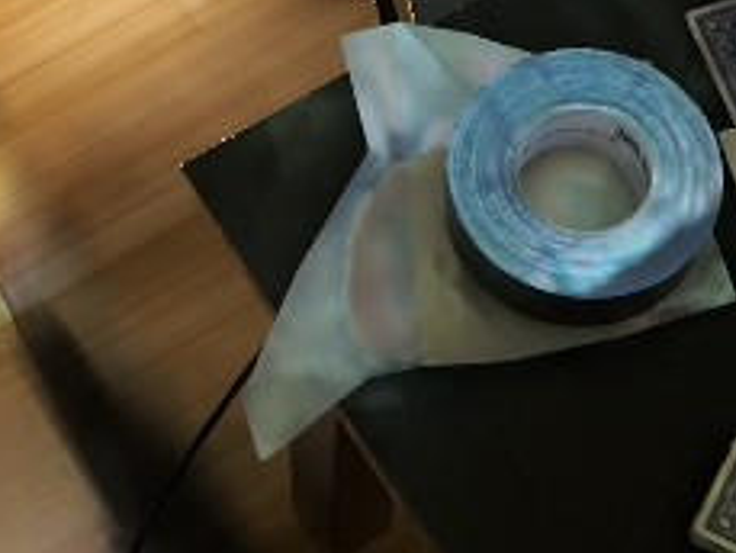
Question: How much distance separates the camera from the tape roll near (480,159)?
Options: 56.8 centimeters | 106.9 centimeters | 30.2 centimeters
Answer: 106.9 centimeters

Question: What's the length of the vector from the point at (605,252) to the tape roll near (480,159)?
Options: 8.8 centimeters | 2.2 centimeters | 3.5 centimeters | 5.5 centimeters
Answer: 8.8 centimeters

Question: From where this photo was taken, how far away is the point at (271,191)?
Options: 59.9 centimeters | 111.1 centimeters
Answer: 111.1 centimeters

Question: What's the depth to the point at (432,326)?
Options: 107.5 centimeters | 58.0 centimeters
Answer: 107.5 centimeters

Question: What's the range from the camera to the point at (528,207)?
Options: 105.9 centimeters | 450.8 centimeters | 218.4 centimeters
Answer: 105.9 centimeters

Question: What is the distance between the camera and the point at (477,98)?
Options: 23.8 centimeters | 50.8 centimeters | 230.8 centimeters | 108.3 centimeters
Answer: 108.3 centimeters

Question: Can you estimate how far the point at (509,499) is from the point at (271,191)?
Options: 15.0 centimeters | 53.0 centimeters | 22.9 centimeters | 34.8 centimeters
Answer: 22.9 centimeters

